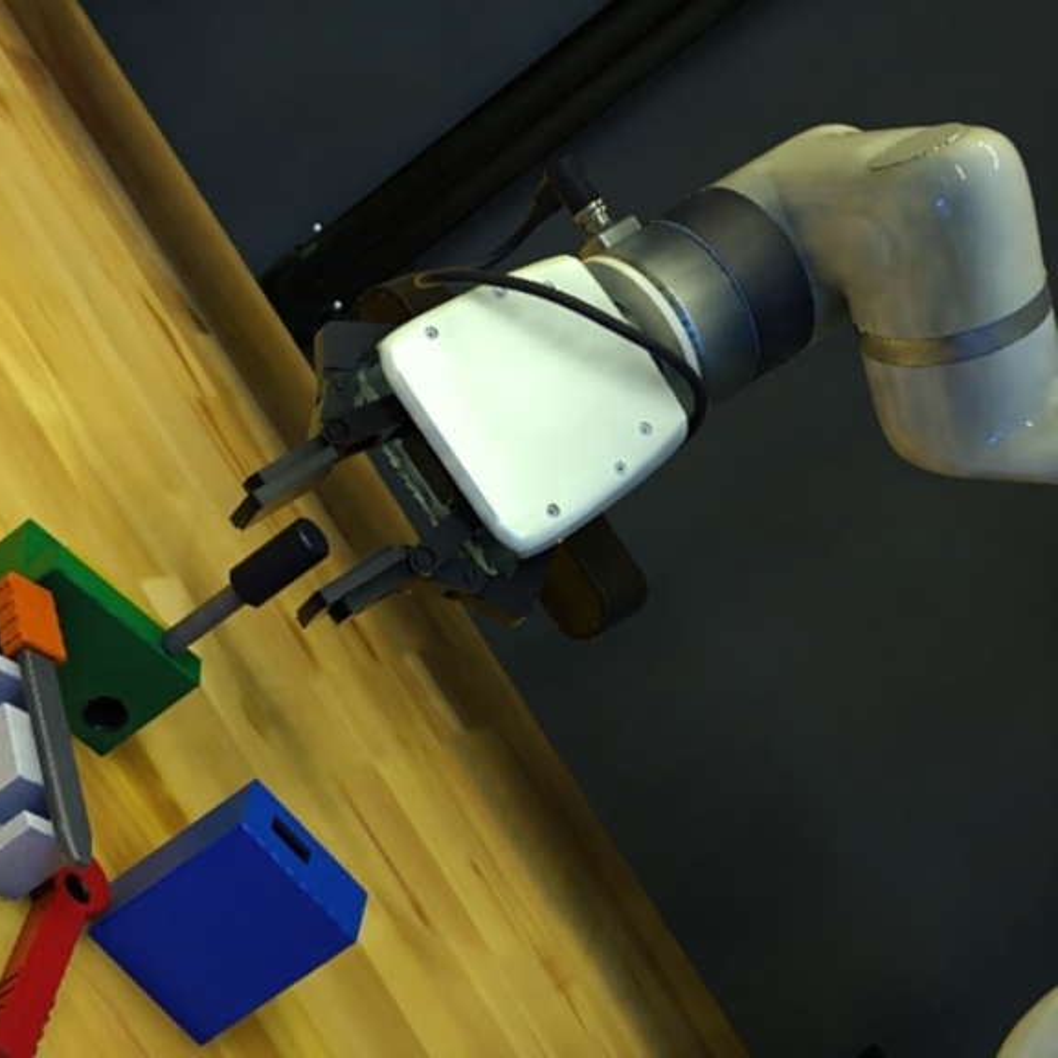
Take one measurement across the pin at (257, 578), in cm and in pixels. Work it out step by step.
True span ≈ 7.8 cm
Edge pixels: (163, 649), (321, 531)
Apparent span = √((321 − 163)² + (649 − 531)²) = 197 px
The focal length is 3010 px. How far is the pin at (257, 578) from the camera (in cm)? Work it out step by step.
Distance from the camera = focal length × true span / apparent span = 3010 × 7.8 / 197 = 119.2 cm
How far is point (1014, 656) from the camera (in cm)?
155.0
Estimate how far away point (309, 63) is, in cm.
170.4
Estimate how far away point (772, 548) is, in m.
1.603
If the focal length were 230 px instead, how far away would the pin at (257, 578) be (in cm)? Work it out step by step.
Distance from the camera = focal length × true span / apparent span = 230 × 7.8 / 197 = 9.1 cm
